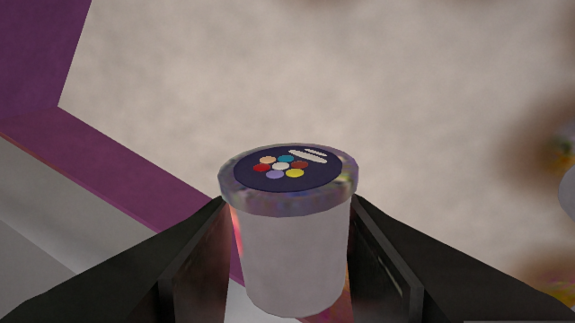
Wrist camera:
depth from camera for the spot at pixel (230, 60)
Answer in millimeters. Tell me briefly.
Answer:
The depth of the spot at pixel (230, 60) is 181 millimetres.
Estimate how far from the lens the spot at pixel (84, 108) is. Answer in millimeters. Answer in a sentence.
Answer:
Judging by eye, the spot at pixel (84, 108) is 216 millimetres from the camera.
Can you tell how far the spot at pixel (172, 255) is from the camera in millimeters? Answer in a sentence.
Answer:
The distance between the camera and the spot at pixel (172, 255) comes out to 77 millimetres.
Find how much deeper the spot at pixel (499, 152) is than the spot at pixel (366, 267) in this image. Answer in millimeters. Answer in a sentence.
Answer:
Behind the spot at pixel (366, 267), at a greater camera distance, sits the spot at pixel (499, 152), by 69 millimetres.
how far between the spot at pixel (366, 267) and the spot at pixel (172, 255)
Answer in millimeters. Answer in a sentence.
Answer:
The actual distance between the spot at pixel (366, 267) and the spot at pixel (172, 255) is close to 53 millimetres.
